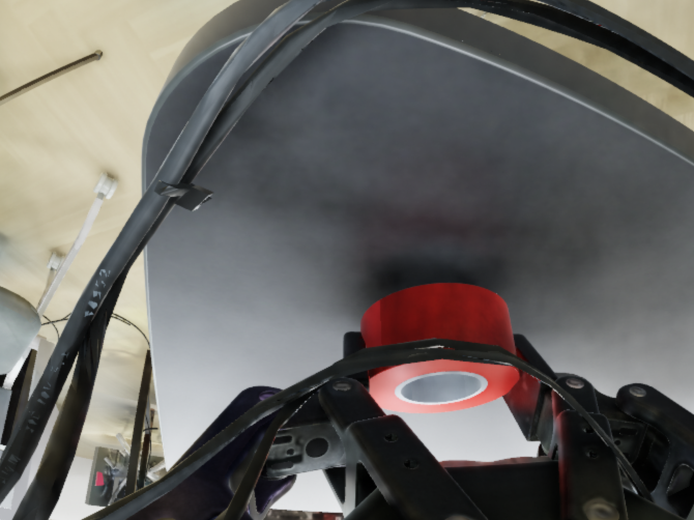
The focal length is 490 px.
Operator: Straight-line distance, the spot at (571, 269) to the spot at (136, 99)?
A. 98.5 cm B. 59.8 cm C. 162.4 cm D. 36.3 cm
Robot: A
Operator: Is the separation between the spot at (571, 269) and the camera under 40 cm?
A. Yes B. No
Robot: A
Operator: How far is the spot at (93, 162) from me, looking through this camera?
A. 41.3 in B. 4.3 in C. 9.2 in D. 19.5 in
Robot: A
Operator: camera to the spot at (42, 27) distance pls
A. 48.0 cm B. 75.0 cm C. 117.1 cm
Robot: B
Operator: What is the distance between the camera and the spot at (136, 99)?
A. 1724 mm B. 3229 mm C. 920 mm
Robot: C
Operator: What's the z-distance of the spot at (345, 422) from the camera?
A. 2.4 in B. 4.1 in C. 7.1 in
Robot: B
